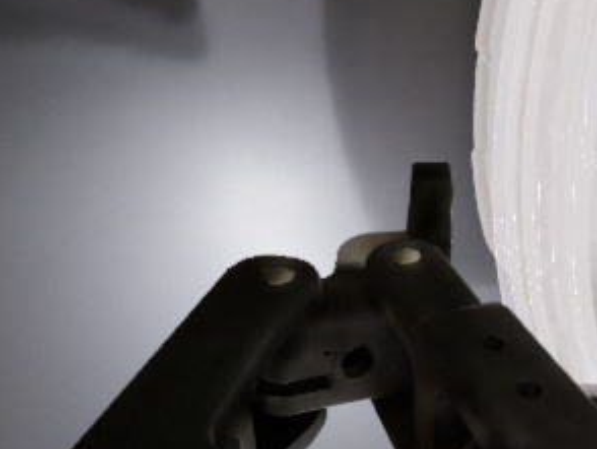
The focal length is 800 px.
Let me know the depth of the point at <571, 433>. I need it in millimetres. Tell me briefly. Estimated at 77 mm.
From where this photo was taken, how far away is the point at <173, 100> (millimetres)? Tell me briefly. Maybe 208 mm.
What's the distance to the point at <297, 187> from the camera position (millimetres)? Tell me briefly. Close to 230 mm.
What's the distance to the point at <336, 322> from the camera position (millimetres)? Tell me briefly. 115 mm.
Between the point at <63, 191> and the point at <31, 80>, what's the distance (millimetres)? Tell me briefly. approx 28 mm
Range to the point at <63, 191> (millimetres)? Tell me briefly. The depth is 206 mm.
